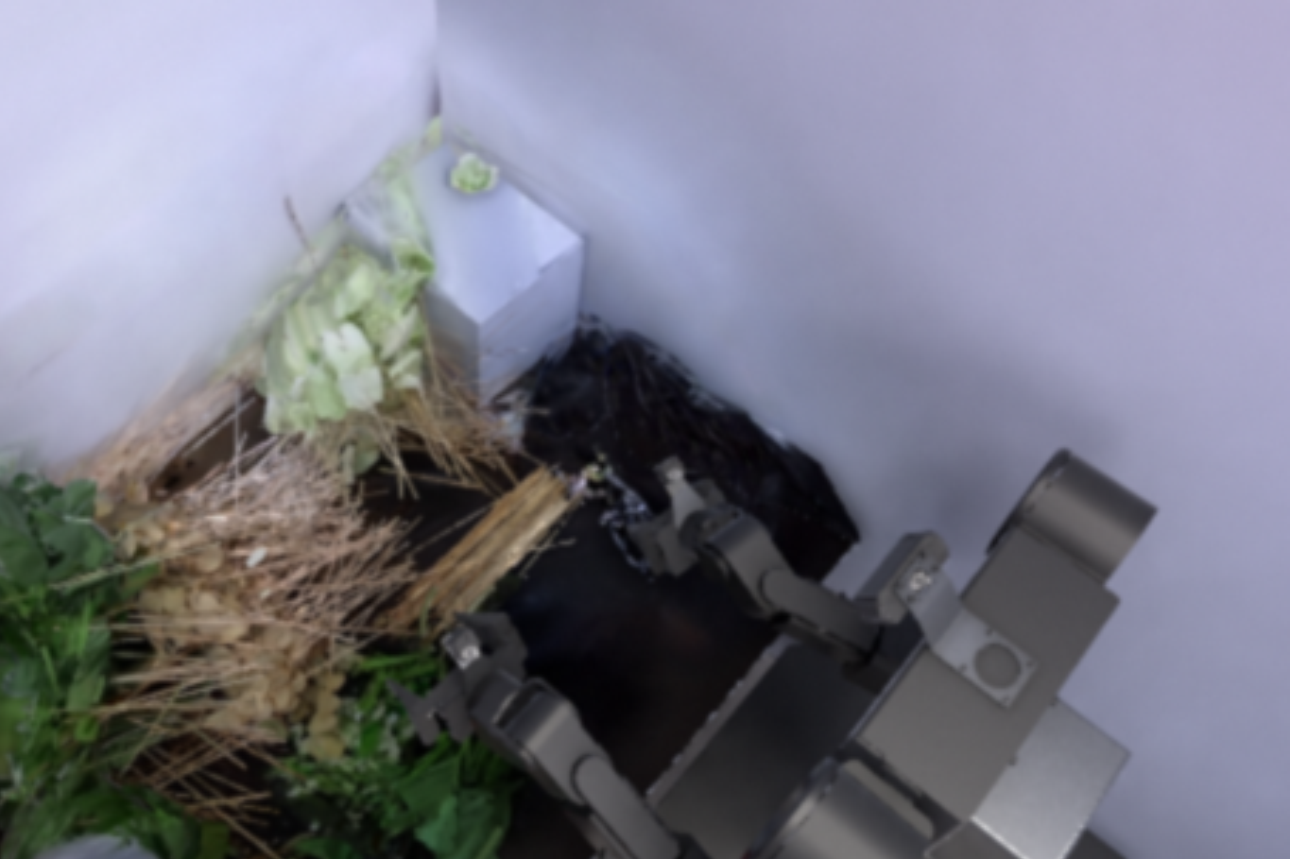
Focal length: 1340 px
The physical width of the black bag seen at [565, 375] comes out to 0.1 m.
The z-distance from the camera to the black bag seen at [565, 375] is 1.8 m.
